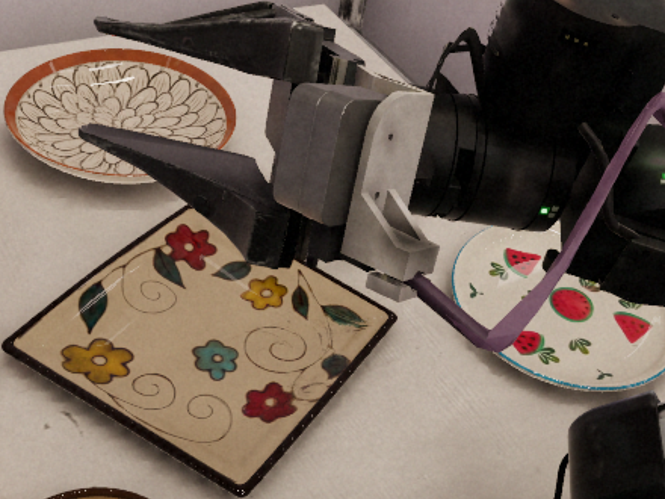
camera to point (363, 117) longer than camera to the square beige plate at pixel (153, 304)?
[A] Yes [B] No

B

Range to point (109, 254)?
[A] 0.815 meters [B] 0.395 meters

A

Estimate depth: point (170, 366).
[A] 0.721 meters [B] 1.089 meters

A

